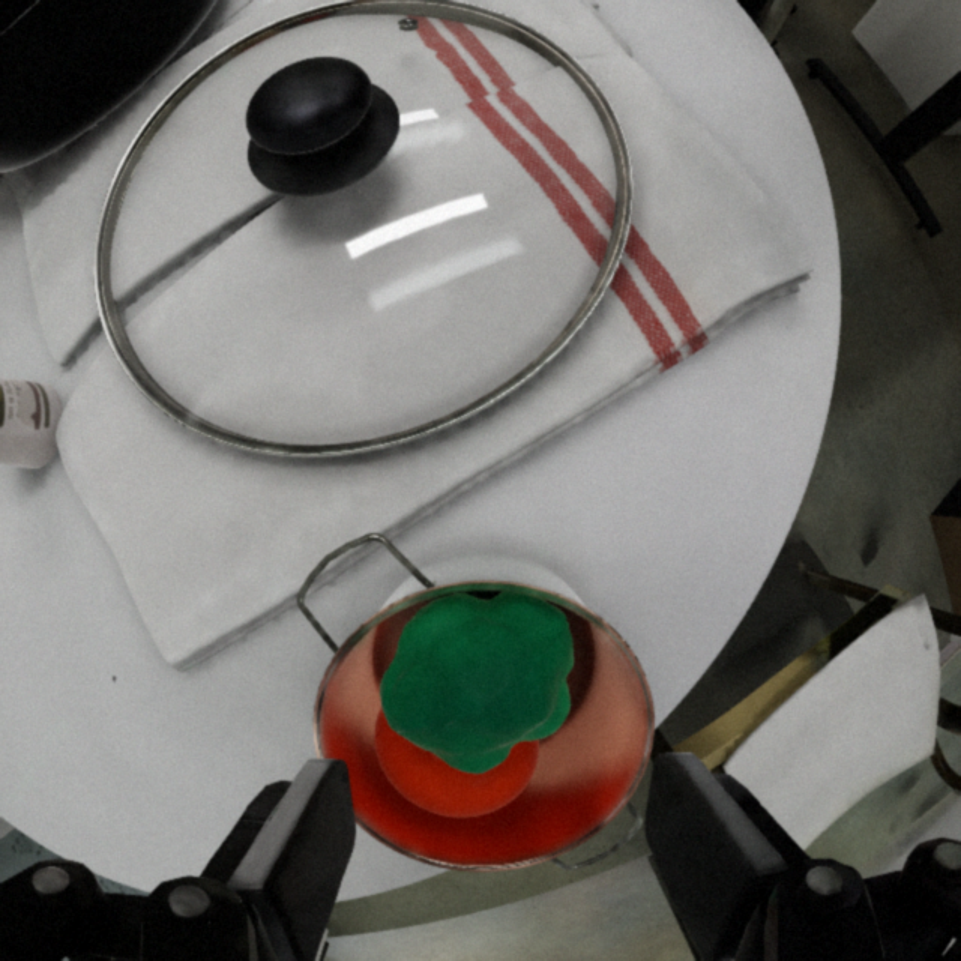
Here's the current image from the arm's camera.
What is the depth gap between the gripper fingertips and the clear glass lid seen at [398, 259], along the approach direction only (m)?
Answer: 0.070 m.
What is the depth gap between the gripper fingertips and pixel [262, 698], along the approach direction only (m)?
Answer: 0.101 m.
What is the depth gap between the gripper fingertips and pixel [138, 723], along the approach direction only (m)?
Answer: 0.100 m.
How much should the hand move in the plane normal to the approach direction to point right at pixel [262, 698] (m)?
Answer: Left by 0.097 m / down by 0.033 m.
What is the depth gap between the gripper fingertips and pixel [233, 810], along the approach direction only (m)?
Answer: 0.100 m.
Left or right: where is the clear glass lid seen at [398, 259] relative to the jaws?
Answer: Left.
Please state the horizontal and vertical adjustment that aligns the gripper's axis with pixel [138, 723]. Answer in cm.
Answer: Left by 17.0 cm / down by 5.8 cm.
